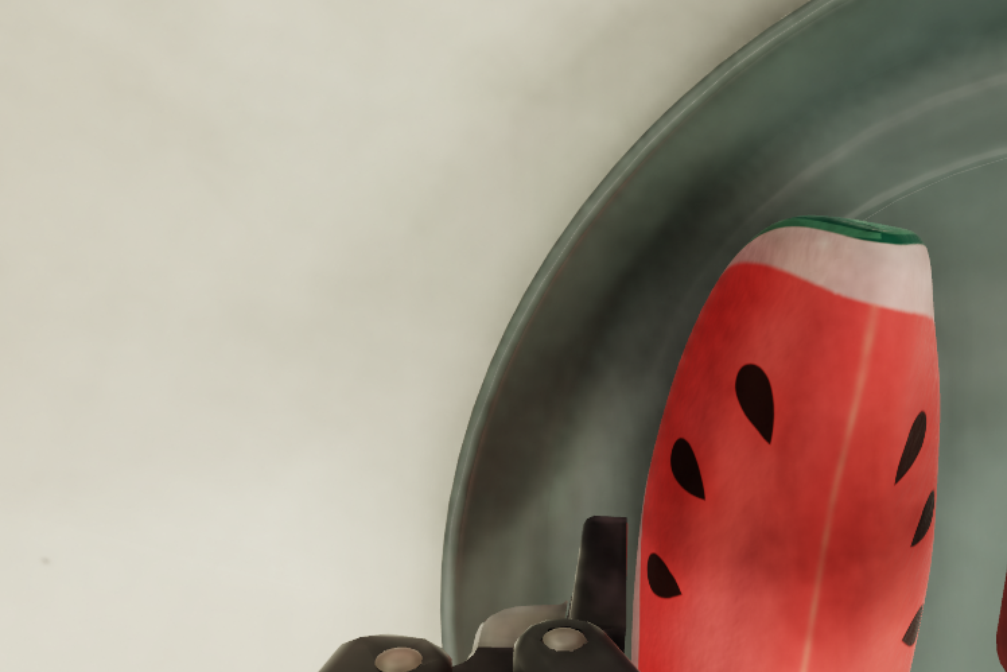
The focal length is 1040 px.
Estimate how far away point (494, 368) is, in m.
0.173
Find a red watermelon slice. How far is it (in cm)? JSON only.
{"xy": [774, 396], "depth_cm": 15.4}
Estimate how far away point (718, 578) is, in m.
0.166
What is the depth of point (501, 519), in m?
0.196
